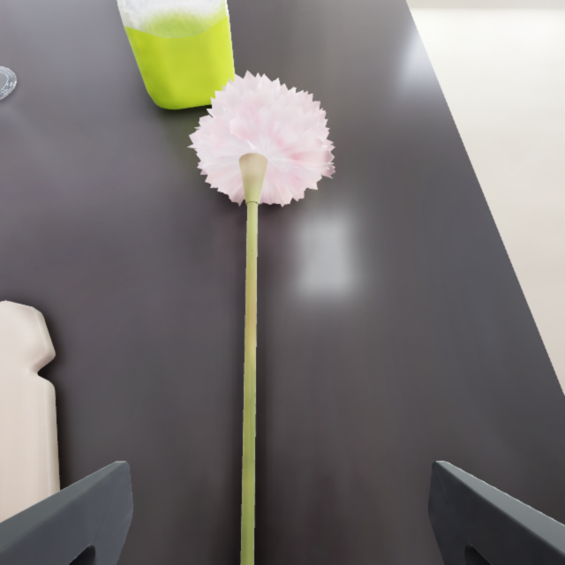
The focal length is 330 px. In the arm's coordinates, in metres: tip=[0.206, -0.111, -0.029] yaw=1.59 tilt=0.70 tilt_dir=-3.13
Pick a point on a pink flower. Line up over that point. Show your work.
Pink flower: pixel (281, 136)
Going straight down, the gripper lands at: (279, 477)
Error right in the image: about 0.000 m
Error up in the image: about 0.129 m
Image right, in the arm's axes = (cos(yaw), sin(yaw)) = (cos(1.59), sin(1.59)) = (-0.019, 1.000)
Image up, in the arm's axes = (-sin(yaw), cos(yaw)) = (-1.000, -0.019)
Move = error right * image right + error up * image up = 0.000 * (-0.019, 1.000) + 0.129 * (-1.000, -0.019) = (-0.129, -0.002) m
Goal = tip + move = (0.206, -0.111) + (-0.129, -0.002) = (0.077, -0.113) m
Length of the move = sqrt((-0.129)^2 + (-0.002)^2) = 0.129 m
Already lined up (within 0.02 m)? 0.129 >= 0.02, so no
